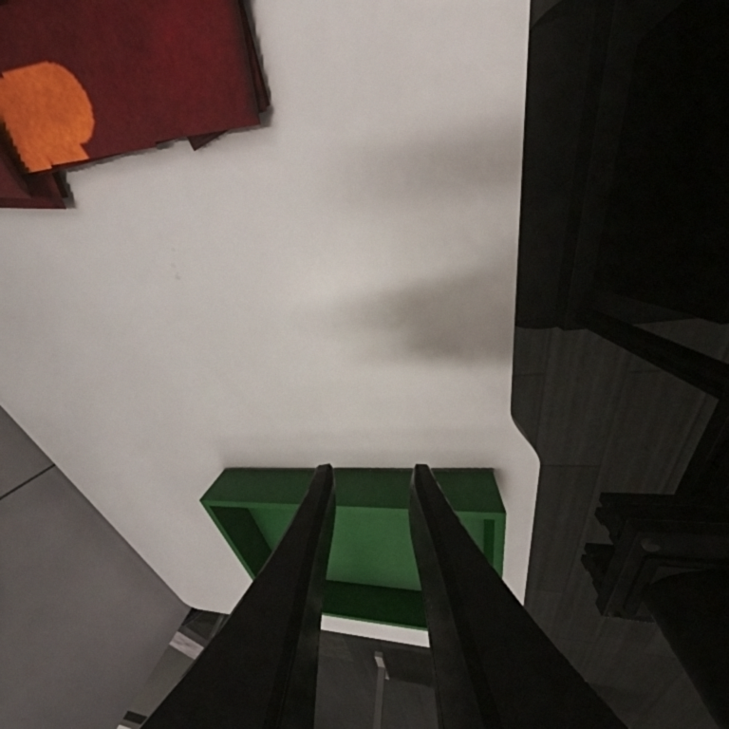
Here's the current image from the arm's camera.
<question>Figure out whether point (29, 344) or point (656, 32) is nearer the camera.</question>
<answer>Point (29, 344)</answer>
<question>Figure out whether point (380, 472) or point (29, 443) is nearer the camera.</question>
<answer>Point (380, 472)</answer>
<question>Figure out whether point (622, 182) or point (123, 140) is nearer the camera.</question>
<answer>Point (123, 140)</answer>
<question>Camera distance of point (63, 444), in cm?</question>
<answer>33.3cm</answer>
